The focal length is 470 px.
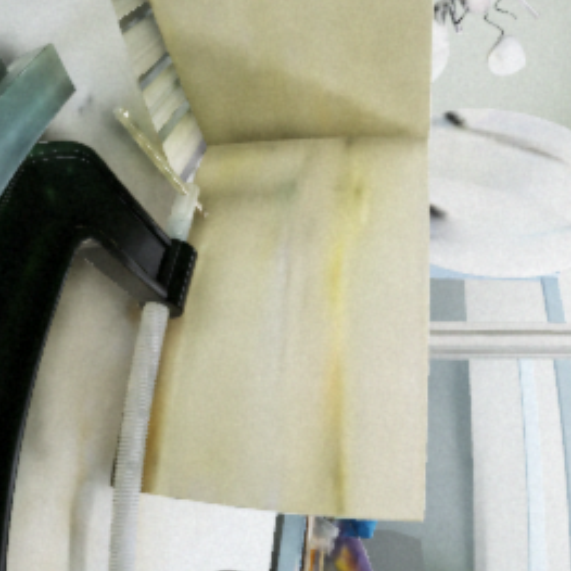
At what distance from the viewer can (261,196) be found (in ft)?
1.021

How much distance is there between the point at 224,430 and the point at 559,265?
1.727 ft

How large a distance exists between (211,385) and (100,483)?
0.082m

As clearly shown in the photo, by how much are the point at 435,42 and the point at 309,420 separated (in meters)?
0.436

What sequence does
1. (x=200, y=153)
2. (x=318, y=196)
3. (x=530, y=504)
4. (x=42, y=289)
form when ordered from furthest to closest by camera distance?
(x=530, y=504) > (x=200, y=153) > (x=318, y=196) > (x=42, y=289)

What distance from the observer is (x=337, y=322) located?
0.811ft

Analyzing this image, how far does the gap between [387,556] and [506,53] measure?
139.4 cm

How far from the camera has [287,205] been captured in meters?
0.301

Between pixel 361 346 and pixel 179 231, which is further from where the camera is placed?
pixel 179 231

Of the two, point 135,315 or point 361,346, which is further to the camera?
point 135,315

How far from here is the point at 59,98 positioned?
169mm

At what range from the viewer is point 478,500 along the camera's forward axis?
1.498m

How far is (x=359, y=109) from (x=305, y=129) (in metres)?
0.043

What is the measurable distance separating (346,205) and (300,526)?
1024 mm

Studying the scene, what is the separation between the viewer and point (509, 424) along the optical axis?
5.473 ft

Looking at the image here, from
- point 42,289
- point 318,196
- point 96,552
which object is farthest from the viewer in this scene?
point 318,196

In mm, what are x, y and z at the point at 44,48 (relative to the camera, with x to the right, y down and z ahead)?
(-100, -94, 156)

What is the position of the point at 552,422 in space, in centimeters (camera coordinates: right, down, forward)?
(107.7, 55.0, 162.2)

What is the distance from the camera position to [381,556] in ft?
4.197

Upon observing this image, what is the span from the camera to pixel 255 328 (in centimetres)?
25.8

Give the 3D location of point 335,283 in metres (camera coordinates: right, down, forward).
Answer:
(0.028, -0.001, 0.261)

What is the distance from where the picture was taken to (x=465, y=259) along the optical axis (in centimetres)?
61.1

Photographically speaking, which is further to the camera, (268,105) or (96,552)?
(268,105)
